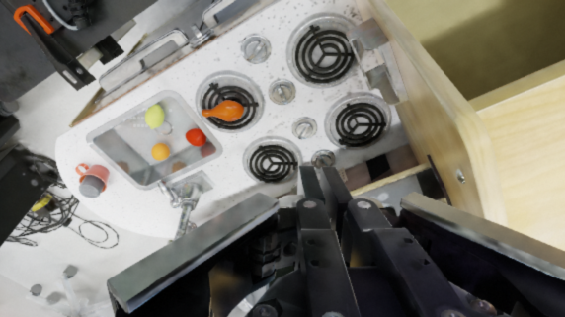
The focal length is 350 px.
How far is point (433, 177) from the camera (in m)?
0.41
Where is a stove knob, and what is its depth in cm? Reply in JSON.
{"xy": [258, 49], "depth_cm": 58.8}
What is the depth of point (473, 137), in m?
0.18
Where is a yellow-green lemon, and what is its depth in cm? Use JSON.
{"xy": [155, 118], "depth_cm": 74.1}
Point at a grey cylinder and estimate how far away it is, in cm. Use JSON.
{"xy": [92, 189], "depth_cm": 74.6}
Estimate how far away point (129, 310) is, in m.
0.08
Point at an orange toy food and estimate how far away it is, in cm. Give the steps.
Pixel: (236, 111)
Endpoints: (201, 110), (243, 110)
Span in pixels = 243 - 201 = 42 px
Real span: about 8.0 cm
Distance from the camera = focal length * real span / span in pixels = 350 * 8.0 / 42 = 66.7 cm
